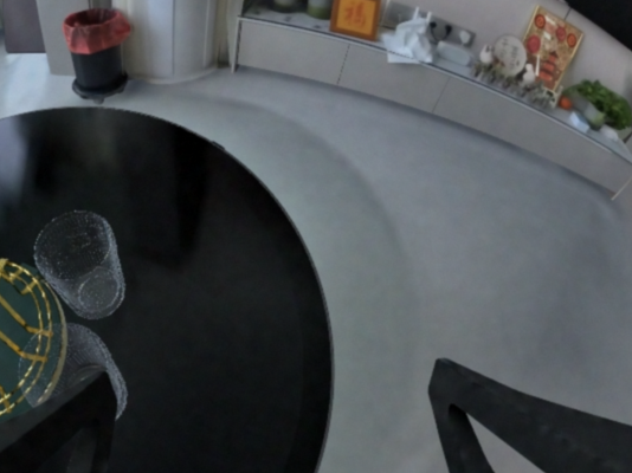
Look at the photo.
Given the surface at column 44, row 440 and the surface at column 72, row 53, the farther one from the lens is the surface at column 72, row 53.
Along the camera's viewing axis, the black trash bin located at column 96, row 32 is 0.94 m out.
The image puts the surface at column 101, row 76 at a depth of 1.08 m.
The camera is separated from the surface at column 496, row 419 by 0.07 m.
